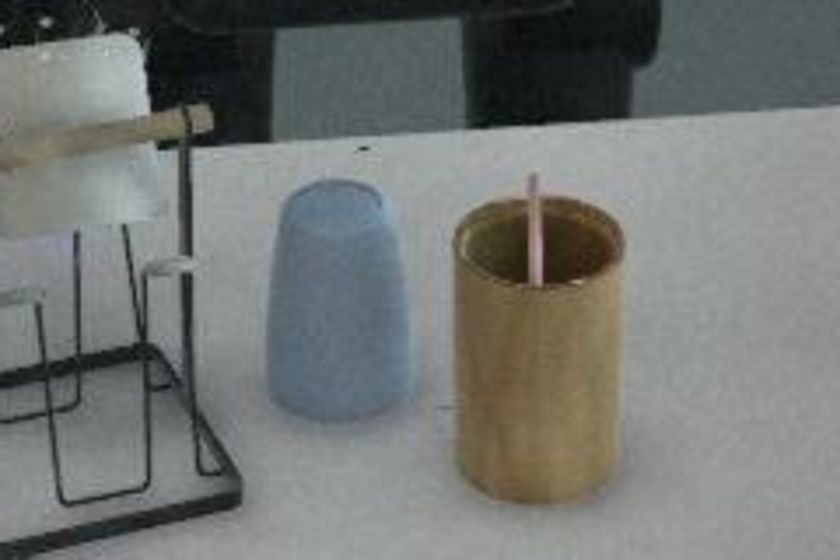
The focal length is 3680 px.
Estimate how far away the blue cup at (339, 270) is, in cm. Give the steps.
Real size ≈ 12.3 cm
Edges: (339, 179), (339, 423)
Apparent size = 423 − 179 = 244 px
Distance from the camera = focal length × real size / apparent size = 3680 × 12.3 / 244 = 185.5 cm
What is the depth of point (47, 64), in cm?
177.8
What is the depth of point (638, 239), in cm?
200.6
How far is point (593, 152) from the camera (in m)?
2.085
